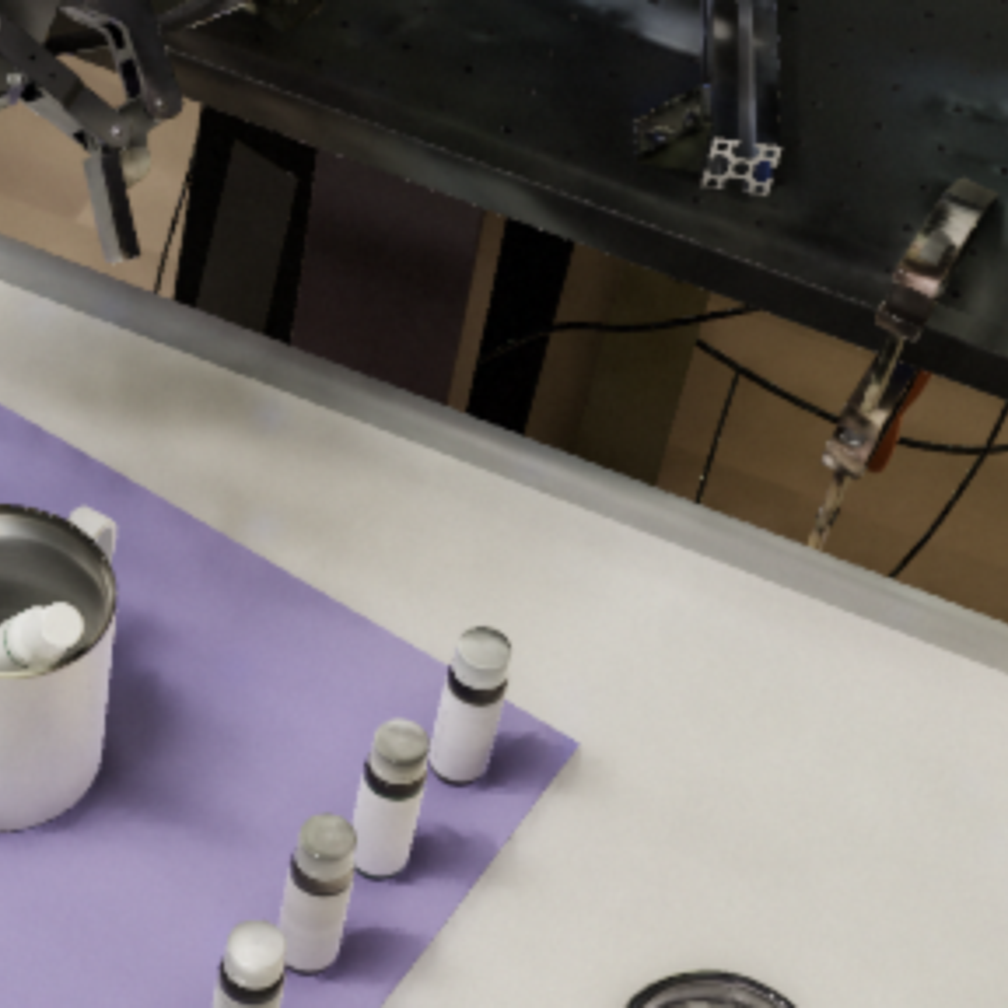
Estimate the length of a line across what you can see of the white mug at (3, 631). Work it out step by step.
Real size ≈ 12.7 cm
Endpoints: (3, 504), (3, 832)
Size in pixels = 832 - 504 = 328 px
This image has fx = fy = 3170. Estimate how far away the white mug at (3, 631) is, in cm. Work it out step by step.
Depth = focal length · real size / size in pixels = 3170 · 12.7 / 328 = 122.7 cm
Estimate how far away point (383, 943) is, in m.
1.221
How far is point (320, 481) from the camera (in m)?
1.378
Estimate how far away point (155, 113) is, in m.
1.109
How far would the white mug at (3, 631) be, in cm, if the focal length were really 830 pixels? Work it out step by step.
Depth = focal length · real size / size in pixels = 830 · 12.7 / 328 = 32.1 cm
